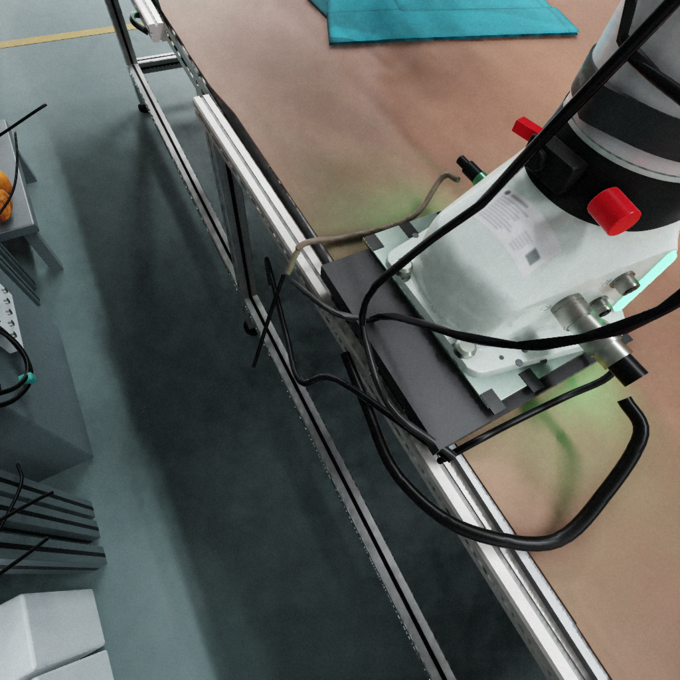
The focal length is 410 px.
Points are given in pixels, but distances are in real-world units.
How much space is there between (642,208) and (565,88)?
46.0 cm

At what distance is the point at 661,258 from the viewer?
0.297 m

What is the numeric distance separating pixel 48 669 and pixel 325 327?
3.053 ft

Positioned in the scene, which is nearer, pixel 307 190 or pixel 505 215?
pixel 505 215

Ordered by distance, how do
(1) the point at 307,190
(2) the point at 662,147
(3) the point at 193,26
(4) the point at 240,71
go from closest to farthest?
(2) the point at 662,147 < (1) the point at 307,190 < (4) the point at 240,71 < (3) the point at 193,26

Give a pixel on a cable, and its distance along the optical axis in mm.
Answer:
(359,234), 411 mm

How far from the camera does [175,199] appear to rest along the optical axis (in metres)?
1.458

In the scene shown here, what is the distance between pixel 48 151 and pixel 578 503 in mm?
1931

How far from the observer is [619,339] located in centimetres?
28.3

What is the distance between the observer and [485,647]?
2.910 feet

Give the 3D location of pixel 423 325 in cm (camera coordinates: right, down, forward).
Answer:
(5.8, -1.0, 28.7)

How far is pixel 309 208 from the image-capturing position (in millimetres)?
430

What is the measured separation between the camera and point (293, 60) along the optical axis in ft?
1.869

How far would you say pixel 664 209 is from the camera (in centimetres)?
26.0

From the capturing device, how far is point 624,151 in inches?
9.59

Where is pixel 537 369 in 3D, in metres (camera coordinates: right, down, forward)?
(0.160, 0.024, 0.332)

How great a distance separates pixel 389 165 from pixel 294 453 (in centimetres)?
78.0

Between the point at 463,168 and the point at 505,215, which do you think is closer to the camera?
the point at 505,215
